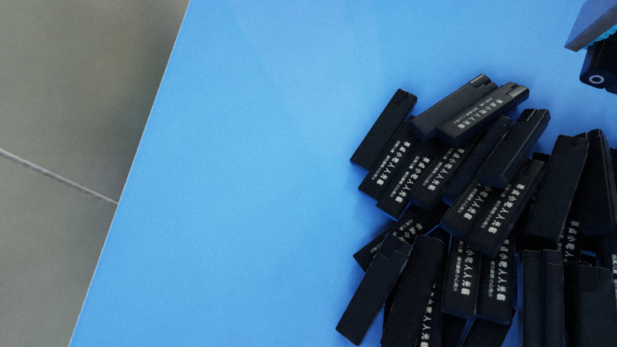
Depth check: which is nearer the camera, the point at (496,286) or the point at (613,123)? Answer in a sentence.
Of the point at (496,286) and the point at (613,123), the camera is closer to the point at (496,286).

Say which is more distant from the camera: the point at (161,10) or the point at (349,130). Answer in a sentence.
Of the pair the point at (161,10) and the point at (349,130), the one farther out is the point at (161,10).

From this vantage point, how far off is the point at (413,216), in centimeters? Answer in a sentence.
The distance from the camera to the point at (413,216) is 30.0 cm.

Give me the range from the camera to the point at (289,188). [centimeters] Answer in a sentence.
The point at (289,188) has a depth from the camera of 34.7 cm.

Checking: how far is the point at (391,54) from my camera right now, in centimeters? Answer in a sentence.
The image puts the point at (391,54) at a depth of 37.3 cm.

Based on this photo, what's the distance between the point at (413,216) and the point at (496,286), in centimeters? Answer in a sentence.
A string stretched from the point at (413,216) to the point at (496,286) would measure 7.1 cm.

